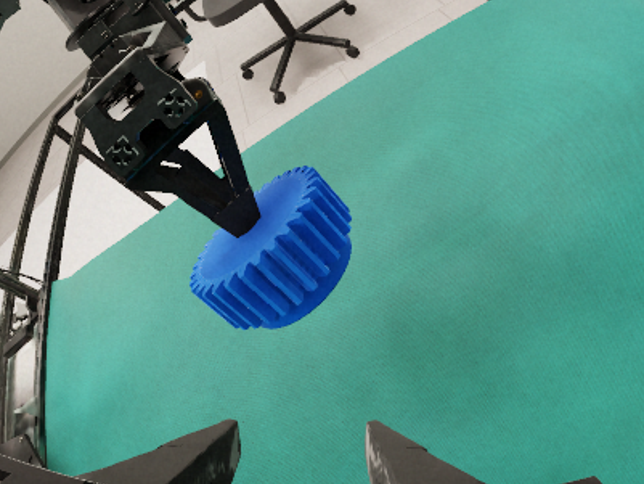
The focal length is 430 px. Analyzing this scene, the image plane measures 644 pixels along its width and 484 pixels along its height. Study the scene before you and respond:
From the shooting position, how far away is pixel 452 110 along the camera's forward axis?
0.366 metres

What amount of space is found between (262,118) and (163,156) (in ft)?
5.521

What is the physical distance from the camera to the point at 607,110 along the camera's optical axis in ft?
0.942

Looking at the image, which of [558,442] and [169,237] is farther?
[169,237]

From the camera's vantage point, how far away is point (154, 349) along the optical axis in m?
0.412

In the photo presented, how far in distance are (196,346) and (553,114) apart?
0.378 meters

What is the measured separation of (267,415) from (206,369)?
0.082 metres

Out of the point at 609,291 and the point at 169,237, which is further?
the point at 169,237

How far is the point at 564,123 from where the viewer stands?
303 millimetres

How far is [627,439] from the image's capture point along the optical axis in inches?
7.57

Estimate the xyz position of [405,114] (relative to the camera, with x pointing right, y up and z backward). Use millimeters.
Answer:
(79, 120, -390)

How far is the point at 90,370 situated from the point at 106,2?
0.418 m

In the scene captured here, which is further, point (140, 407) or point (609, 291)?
point (140, 407)

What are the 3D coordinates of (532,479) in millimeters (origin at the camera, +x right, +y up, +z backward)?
(125, -145, -212)

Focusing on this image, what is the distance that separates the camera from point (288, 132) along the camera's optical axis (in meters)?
0.462

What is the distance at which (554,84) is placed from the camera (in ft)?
1.059

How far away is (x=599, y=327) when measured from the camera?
0.231 meters
